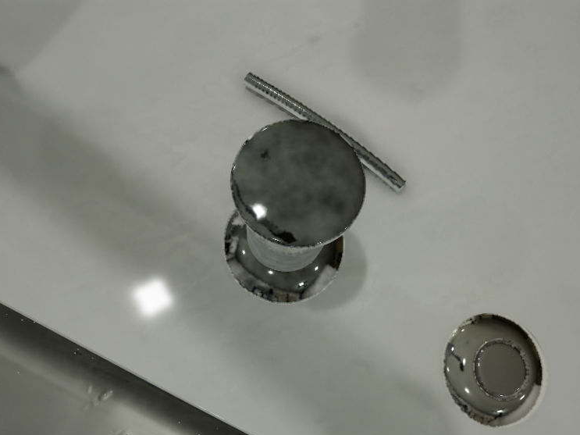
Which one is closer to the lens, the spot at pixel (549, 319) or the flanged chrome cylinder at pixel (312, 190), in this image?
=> The flanged chrome cylinder at pixel (312, 190) is closer to the camera.
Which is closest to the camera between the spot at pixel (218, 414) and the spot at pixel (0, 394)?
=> Going with the spot at pixel (218, 414).
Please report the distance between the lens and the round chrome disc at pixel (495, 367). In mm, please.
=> Close to 192 millimeters.
